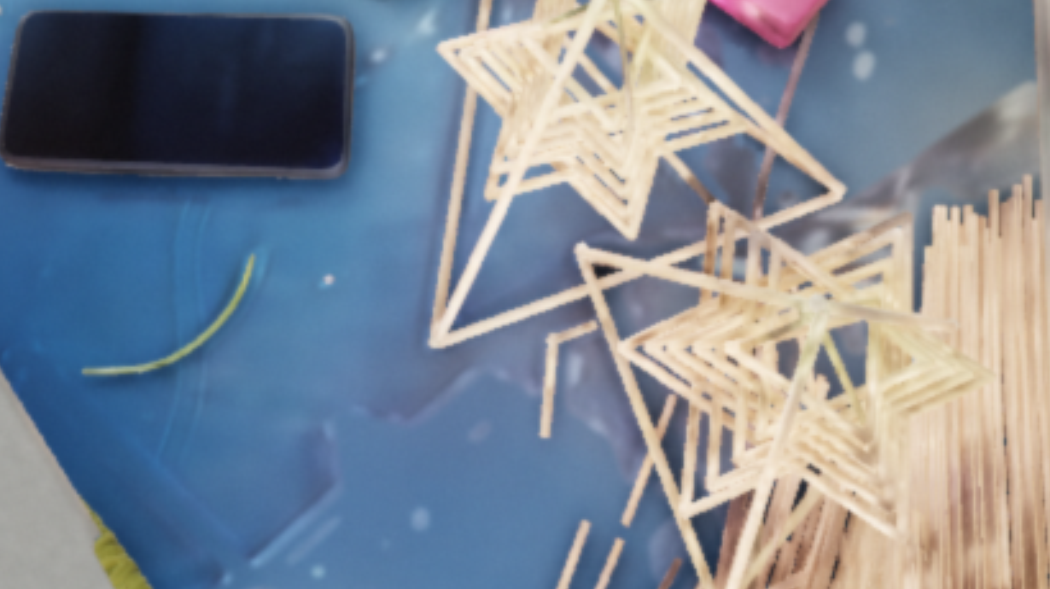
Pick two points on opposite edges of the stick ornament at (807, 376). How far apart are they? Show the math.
Actual size ≈ 12.5 cm
Opposite edges: (747, 220), (863, 519)
Size in the image = sqrt((863 - 747)^2 + (519 - 220)^2) = 321 px
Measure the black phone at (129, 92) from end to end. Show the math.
Actual size ≈ 16.6 cm
Opposite edges: (5, 90), (352, 96)
Size in the image = sqrt((352 - 5)^2 + (96 - 90)^2) = 347 px
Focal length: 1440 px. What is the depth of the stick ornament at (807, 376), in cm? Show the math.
Depth = focal length * actual size / size in the image = 1440 * 12.5 / 321 = 56.1 cm
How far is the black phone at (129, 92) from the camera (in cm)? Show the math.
Depth = focal length * actual size / size in the image = 1440 * 16.6 / 347 = 68.9 cm
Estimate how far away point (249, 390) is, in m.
0.643
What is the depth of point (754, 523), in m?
0.555
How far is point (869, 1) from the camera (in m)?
0.690
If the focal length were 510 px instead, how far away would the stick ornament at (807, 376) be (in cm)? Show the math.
Depth = focal length * actual size / size in the image = 510 * 12.5 / 321 = 19.9 cm
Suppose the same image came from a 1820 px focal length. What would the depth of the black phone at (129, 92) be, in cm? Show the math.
Depth = focal length * actual size / size in the image = 1820 * 16.6 / 347 = 87.1 cm
